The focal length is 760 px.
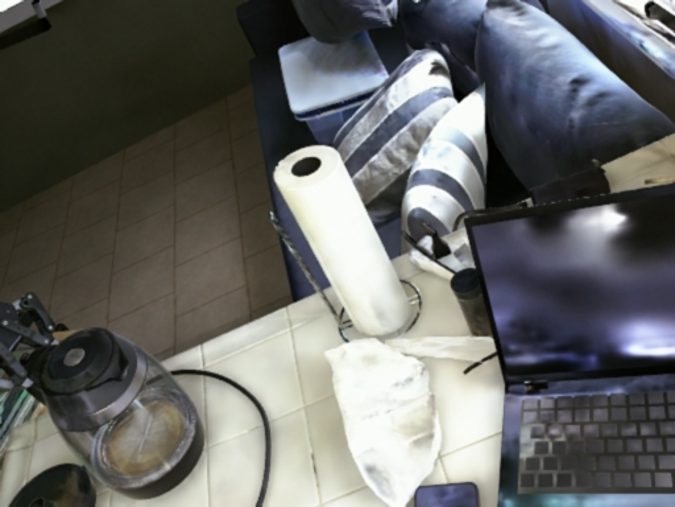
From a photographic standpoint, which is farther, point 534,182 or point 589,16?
point 589,16

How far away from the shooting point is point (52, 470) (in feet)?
3.664

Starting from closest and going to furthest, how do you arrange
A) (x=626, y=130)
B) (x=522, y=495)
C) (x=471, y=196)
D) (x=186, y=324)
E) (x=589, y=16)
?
1. (x=522, y=495)
2. (x=626, y=130)
3. (x=471, y=196)
4. (x=589, y=16)
5. (x=186, y=324)

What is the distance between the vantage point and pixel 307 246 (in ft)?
6.937

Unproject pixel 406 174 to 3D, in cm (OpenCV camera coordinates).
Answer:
(17.7, -20.1, 194.1)

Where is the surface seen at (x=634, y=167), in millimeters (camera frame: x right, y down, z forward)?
(433, -126, 1104)

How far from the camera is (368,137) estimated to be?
203.1 cm

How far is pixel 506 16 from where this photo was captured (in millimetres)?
1765

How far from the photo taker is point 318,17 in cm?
232.0

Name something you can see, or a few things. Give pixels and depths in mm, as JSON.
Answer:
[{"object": "black power cord", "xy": [181, 372], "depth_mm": 1159}, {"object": "white paper towel roll", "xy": [340, 229], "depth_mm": 935}, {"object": "glass kettle", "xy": [165, 435], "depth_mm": 958}]

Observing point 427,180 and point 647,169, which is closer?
point 647,169

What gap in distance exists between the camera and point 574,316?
0.845m

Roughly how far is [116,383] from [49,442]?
0.381m

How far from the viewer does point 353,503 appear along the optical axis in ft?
2.953

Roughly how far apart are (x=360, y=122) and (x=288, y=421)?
122.6cm

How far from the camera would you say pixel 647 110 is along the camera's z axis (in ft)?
4.688

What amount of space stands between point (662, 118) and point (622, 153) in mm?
128

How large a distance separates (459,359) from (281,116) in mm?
1845
